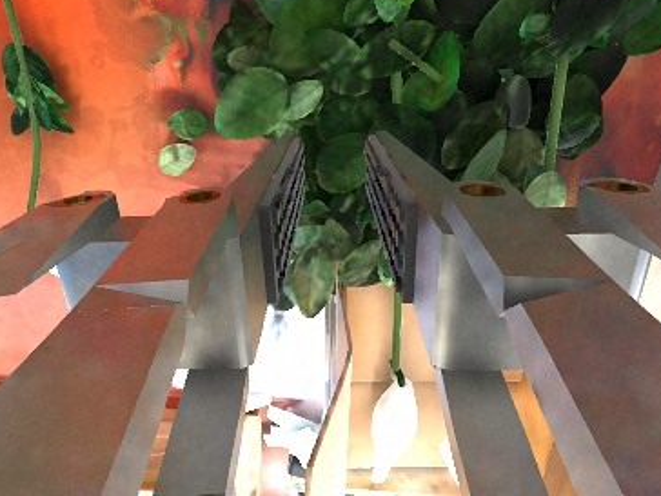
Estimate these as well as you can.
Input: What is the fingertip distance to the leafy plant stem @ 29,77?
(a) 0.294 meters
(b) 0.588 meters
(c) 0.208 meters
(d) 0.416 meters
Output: a
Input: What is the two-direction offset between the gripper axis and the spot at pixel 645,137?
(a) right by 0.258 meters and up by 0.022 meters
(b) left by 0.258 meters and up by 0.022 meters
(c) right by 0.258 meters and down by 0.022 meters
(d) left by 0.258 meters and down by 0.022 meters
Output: c
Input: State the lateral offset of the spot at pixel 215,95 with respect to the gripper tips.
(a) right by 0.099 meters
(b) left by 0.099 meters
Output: b
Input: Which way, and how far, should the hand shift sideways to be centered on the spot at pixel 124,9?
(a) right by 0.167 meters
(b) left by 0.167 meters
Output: b
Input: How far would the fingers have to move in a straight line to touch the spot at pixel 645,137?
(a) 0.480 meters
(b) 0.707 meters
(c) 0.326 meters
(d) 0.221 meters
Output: c
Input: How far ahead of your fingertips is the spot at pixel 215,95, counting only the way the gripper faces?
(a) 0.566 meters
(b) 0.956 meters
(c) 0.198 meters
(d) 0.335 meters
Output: c
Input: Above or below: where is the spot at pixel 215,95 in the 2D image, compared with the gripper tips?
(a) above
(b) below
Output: a
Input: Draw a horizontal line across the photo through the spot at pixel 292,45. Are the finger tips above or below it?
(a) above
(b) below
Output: b
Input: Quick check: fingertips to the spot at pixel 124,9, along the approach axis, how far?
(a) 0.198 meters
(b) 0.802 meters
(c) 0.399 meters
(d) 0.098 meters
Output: a
